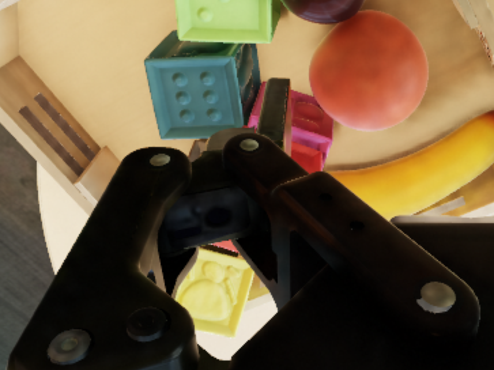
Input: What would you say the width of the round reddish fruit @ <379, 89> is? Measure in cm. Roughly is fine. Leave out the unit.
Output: 7
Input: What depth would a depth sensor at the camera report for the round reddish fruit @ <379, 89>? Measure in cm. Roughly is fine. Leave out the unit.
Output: 30
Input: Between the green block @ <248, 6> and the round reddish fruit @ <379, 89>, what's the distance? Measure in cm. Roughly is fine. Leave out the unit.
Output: 9
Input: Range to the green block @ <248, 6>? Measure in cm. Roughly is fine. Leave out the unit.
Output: 30
